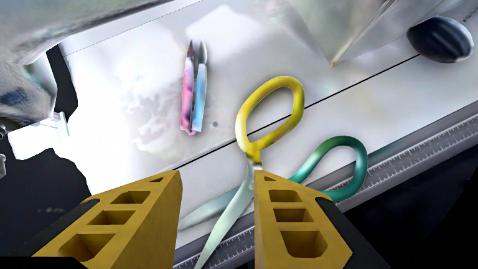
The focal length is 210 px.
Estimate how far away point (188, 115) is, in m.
0.227
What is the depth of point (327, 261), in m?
0.046
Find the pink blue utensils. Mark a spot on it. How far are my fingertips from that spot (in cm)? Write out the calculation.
Where the fingertips would meet: at (217, 176), depth ≈ 10.3 cm
Pink blue utensils: at (187, 104), depth ≈ 22.9 cm
Ahead = object depth - fingertip depth = 22.9 - 10.3 = 12.6 cm
Right of the fingertips ≈ -4.6 cm
Down from the fingertips ≈ -5.3 cm
Total distance = √(ahead² + right² + down²) = √(12.6² + (-4.6)² + (-5.3)²) = 14.4 cm
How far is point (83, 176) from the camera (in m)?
0.223
